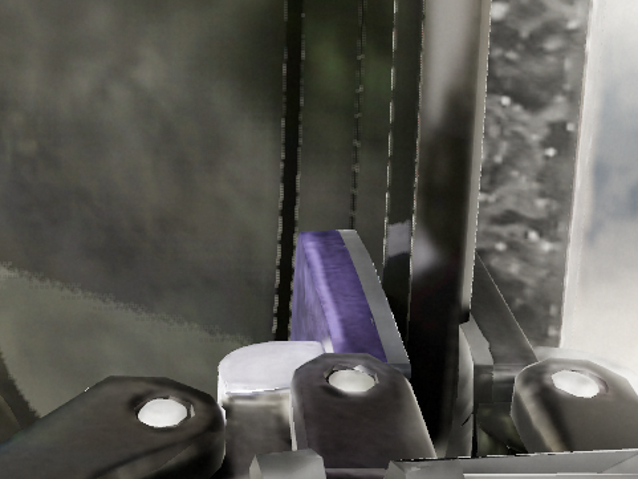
### Estimate the distance between the camera and the point at <47, 199>. Use m. Tell me briefly.
I'd say 0.230 metres.

### How much extra distance from the camera does the point at <166, 129> have compared with the point at <401, 328> (m)? Tell me briefly.
Roughly 0.061 metres.

### how far away is the point at <35, 262> from the camera in this shot
Use m. Tell me briefly.
Close to 0.236 metres.

### What's the camera depth reading for the point at <303, 177> (m)? Tell me briefly.
It's 0.207 metres away.

### How far away from the viewer does the point at <328, 41> sit (m)? Tell me briefly.
It's 0.197 metres away.

